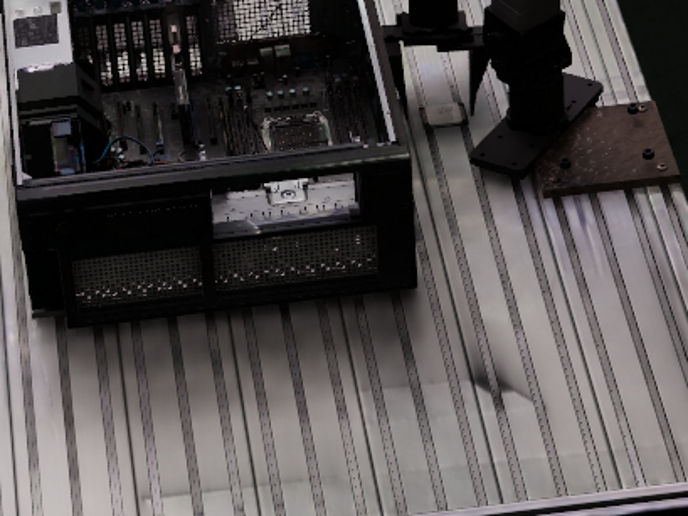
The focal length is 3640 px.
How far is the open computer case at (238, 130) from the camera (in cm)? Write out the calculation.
True size ≈ 41.8 cm
Edge pixels: (12, 157), (400, 111)
Apparent size = sqrt((400 - 12)^2 + (157 - 111)^2) = 391 px
Distance = focal length * true size / apparent size = 3640 * 41.8 / 391 = 389.1 cm
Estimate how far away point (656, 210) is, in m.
3.995
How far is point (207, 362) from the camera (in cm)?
382.6
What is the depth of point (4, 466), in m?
3.706
